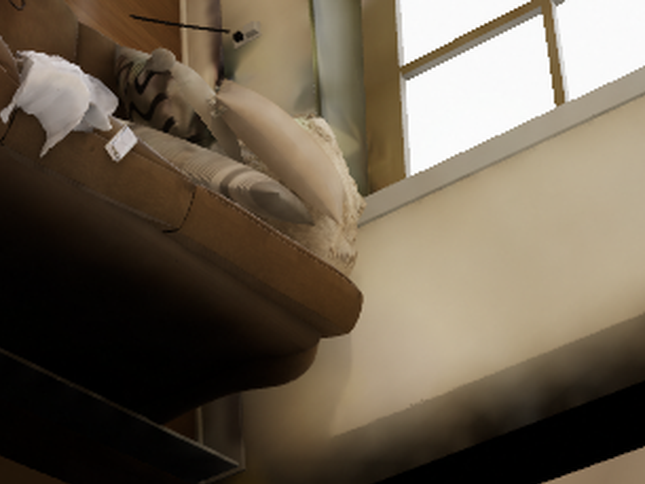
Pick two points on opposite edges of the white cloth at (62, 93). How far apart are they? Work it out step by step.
Actual size ~ 18.5 cm
Edge pixels: (49, 147), (70, 63)
Apparent size = sqrt((70 - 49)**2 + (147 - 63)**2) = 87 px
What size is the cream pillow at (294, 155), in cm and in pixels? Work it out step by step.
Actual size ~ 49.3 cm
Edge pixels: (218, 84), (344, 202)
Apparent size = sqrt((344 - 218)**2 + (202 - 84)**2) = 173 px
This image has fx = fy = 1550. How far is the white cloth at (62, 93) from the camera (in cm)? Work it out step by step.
Distance = focal length * actual size / apparent size = 1550 * 18.5 / 87 = 329.6 cm
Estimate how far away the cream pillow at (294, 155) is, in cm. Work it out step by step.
Distance = focal length * actual size / apparent size = 1550 * 49.3 / 173 = 441.7 cm
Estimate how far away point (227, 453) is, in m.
4.81
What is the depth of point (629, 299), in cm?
424.0
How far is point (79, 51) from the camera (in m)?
4.28
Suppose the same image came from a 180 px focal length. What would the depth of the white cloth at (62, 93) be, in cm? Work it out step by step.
Distance = focal length * actual size / apparent size = 180 * 18.5 / 87 = 38.3 cm
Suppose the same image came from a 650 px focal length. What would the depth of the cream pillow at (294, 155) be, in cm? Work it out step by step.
Distance = focal length * actual size / apparent size = 650 * 49.3 / 173 = 185.2 cm
